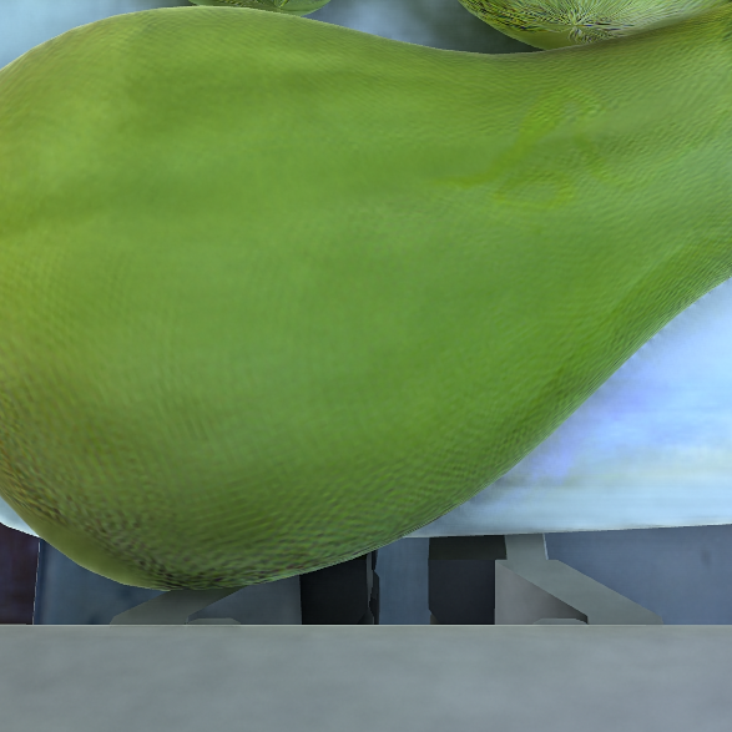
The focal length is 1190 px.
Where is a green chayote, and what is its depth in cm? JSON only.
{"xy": [205, 208], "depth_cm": 11.5}
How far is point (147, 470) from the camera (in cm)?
11.8
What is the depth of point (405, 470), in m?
0.12
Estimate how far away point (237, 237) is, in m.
0.12
